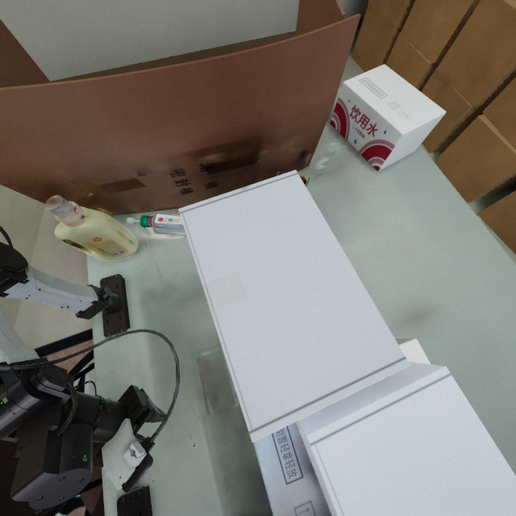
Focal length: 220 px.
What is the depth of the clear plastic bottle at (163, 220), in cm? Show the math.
True size ≈ 7.7 cm
Opposite edges: (162, 232), (164, 212)
Apparent size = √((164 − 162)² + (232 − 212)²) = 20 px
Distance = focal length × true size ÷ apparent size = 220 × 7.7 ÷ 20 = 84.7 cm
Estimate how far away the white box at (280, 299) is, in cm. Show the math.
True size ≈ 35.4 cm
Opposite edges: (228, 192), (331, 403)
Apparent size = √((331 − 228)² + (403 − 192)²) = 235 px
Distance = focal length × true size ÷ apparent size = 220 × 35.4 ÷ 235 = 33.1 cm
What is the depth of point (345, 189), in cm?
92.5
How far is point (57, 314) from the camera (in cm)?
124.1
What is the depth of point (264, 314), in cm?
32.2
